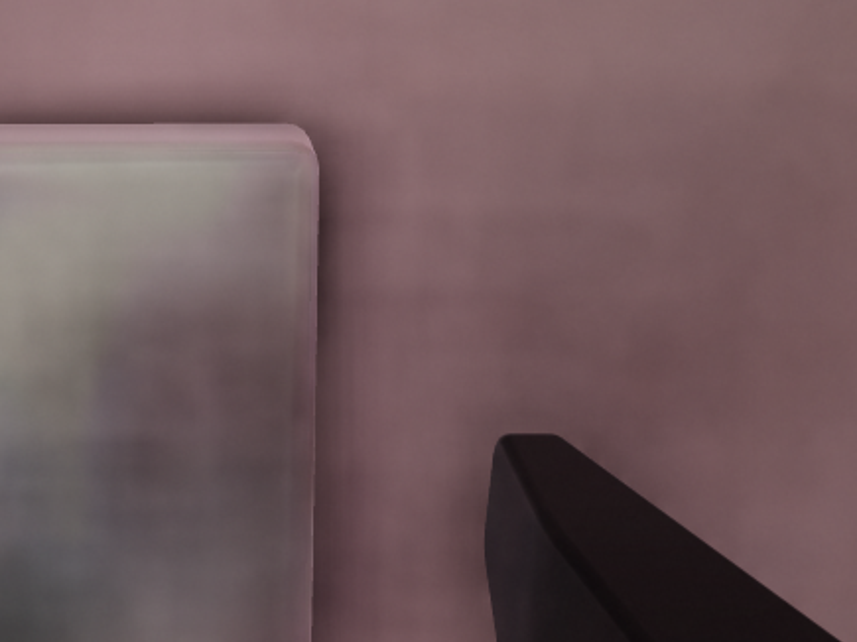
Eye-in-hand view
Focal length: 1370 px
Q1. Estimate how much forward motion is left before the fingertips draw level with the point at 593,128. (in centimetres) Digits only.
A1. 2.8

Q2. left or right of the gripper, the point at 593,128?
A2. right

